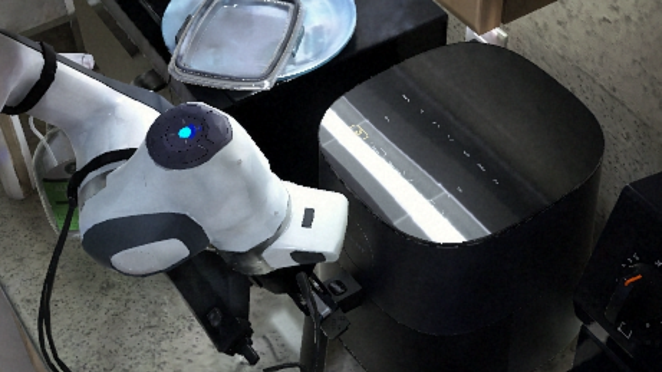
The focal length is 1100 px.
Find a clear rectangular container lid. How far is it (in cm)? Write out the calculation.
Pixel: (229, 30)
Edge pixels: (176, 45), (299, 45)
Size in the image = 299 - 176 = 123 px
Physical size: about 13.6 cm
Depth = focal length * physical size / size in the image = 1100 * 13.6 / 123 = 121.6 cm
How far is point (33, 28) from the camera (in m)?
1.59
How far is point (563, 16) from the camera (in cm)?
115.1
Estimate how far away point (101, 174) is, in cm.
95.9
